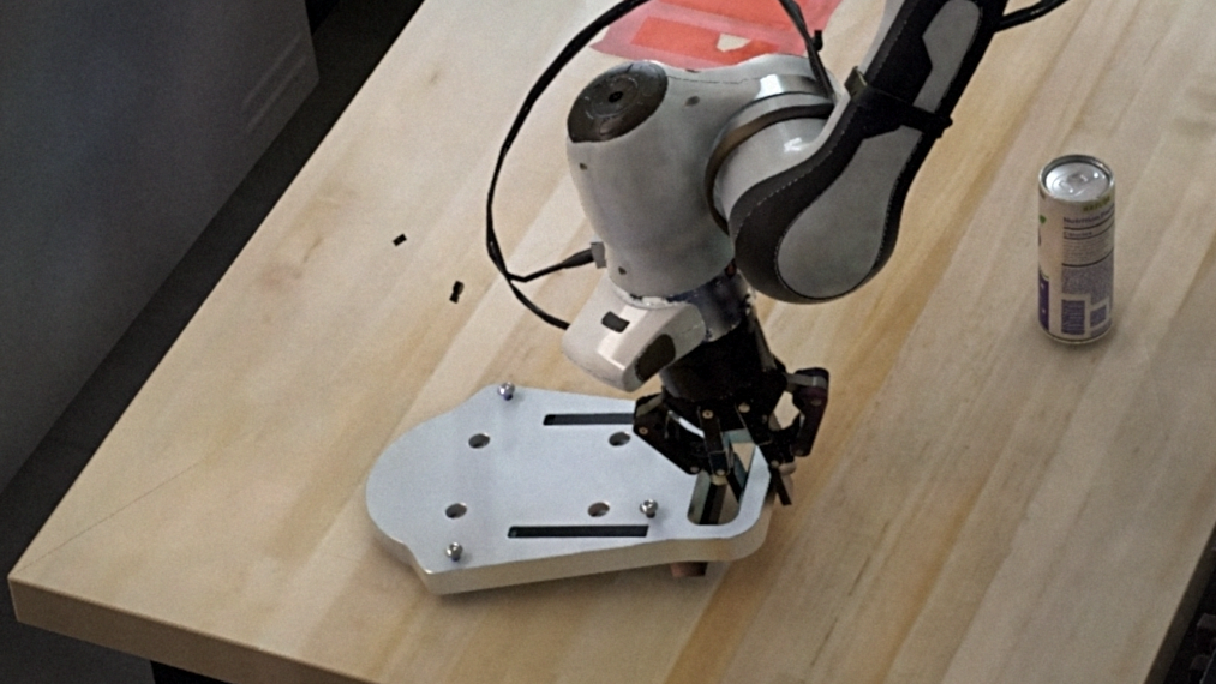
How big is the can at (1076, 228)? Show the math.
True span ≈ 13.8 cm
Edge pixels: (1075, 342), (1077, 153)
Apparent span = sqrt((1077 - 1075)^2 + (342 - 153)^2) = 189 px
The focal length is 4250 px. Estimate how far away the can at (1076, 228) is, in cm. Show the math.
Depth = focal length * true span / apparent span = 4250 * 13.8 / 189 = 310.3 cm
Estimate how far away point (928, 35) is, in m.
2.51
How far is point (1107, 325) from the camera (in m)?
2.98
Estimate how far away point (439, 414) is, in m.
2.96
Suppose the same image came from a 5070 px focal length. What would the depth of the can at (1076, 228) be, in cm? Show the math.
Depth = focal length * true span / apparent span = 5070 * 13.8 / 189 = 370.2 cm
